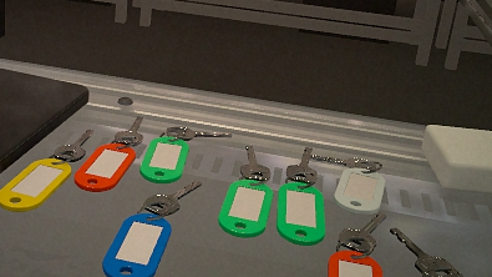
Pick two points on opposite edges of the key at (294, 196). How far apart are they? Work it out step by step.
Actual span ≈ 2.3 cm
Endpoints: (277, 196), (323, 196)
Span in the image = 323 - 277 = 46 px
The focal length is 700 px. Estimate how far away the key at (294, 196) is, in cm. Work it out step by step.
Distance = focal length × actual span / span in the image = 700 × 2.3 / 46 = 35.0 cm
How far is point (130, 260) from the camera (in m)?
0.28
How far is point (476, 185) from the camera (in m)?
0.36
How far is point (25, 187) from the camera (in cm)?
33.1
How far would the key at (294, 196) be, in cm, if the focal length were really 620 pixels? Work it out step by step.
Distance = focal length × actual span / span in the image = 620 × 2.3 / 46 = 31.0 cm
